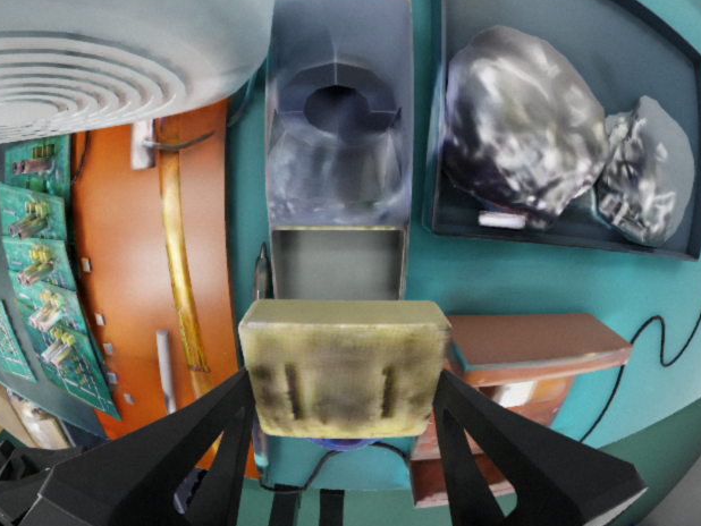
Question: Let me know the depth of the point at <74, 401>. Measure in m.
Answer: about 0.248 m

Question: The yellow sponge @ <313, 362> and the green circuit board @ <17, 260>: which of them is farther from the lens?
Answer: the green circuit board

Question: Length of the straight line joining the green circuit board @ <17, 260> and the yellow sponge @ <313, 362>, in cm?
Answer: about 31.9 cm

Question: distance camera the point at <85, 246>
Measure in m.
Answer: about 0.184 m

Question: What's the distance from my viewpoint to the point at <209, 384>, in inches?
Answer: about 8.6 in

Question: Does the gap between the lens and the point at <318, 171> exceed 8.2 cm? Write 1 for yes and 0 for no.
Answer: 1

